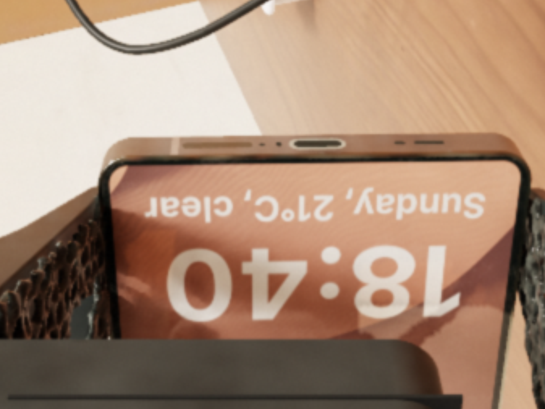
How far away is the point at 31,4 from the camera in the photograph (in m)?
1.002

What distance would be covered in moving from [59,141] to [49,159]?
0.083 ft

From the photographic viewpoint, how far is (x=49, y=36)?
1024mm

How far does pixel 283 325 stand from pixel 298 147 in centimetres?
3.5

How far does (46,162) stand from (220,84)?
0.175 m

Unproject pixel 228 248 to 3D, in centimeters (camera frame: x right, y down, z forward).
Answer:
(-0.8, 0.8, 17.6)

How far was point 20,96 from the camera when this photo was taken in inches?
37.02

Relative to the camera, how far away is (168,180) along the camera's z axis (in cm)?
16.9

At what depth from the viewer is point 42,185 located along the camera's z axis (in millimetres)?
829

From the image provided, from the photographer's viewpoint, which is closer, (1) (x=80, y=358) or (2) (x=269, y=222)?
(1) (x=80, y=358)

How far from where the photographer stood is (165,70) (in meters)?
0.949

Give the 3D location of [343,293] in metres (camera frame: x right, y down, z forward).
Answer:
(0.013, 0.016, 0.182)

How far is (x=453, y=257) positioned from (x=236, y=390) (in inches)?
3.36

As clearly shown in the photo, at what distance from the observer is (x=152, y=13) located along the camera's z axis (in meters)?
1.039

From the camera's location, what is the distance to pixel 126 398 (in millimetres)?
101

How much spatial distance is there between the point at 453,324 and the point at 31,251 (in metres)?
0.082

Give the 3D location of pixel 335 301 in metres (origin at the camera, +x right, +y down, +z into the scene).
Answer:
(0.011, 0.017, 0.182)

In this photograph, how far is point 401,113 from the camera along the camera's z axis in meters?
0.467

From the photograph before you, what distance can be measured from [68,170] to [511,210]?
70.0 centimetres
